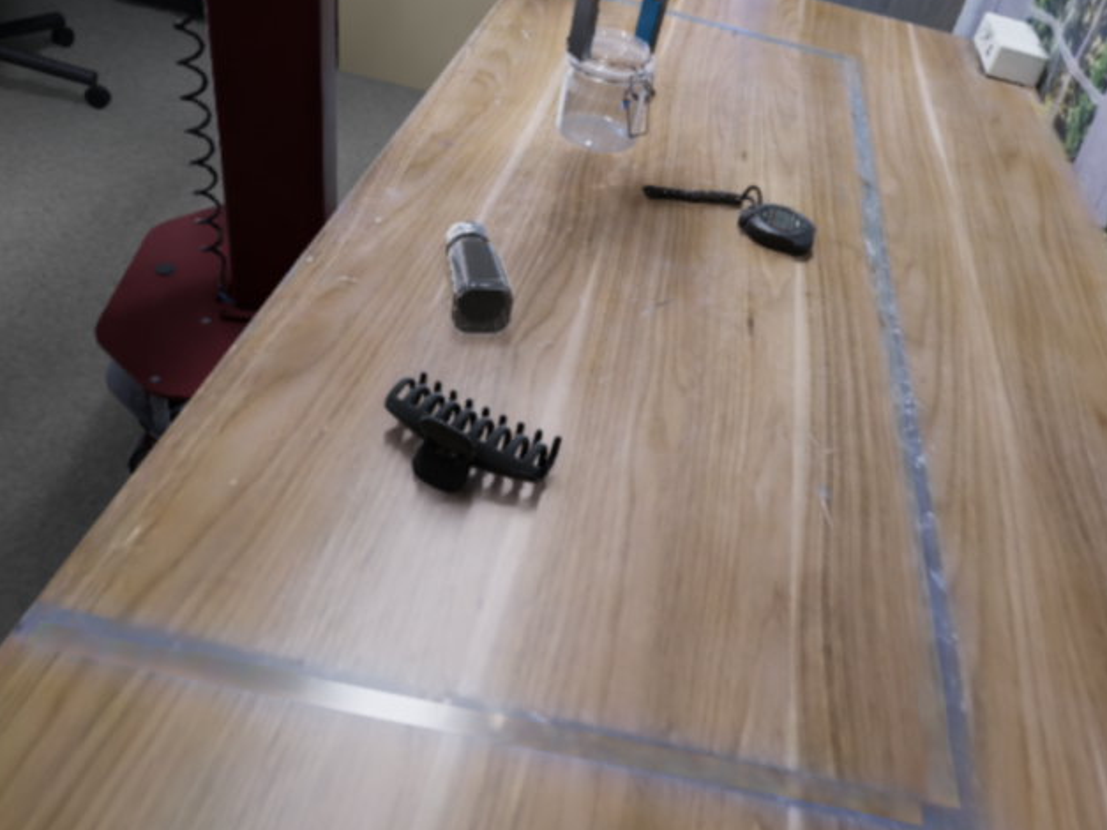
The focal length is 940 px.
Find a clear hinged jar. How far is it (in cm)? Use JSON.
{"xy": [617, 71], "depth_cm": 80.9}
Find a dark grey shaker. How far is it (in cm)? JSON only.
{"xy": [481, 281], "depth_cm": 66.3}
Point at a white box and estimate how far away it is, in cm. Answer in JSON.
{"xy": [1000, 50], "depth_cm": 129.2}
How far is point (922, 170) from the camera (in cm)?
104.9
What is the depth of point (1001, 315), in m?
0.851
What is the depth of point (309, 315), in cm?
66.6
